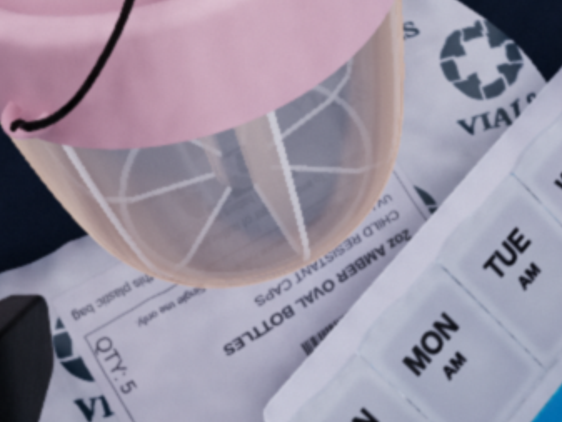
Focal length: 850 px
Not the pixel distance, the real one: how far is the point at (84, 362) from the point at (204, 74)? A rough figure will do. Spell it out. Eleven centimetres.
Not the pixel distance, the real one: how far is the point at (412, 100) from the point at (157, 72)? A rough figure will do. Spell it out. Eleven centimetres.
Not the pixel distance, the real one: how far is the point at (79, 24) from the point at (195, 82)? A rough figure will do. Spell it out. Two centimetres.
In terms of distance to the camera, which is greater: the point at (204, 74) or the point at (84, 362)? The point at (84, 362).
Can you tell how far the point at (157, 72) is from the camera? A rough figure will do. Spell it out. Thirteen centimetres.
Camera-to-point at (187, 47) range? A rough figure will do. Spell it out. Thirteen centimetres.
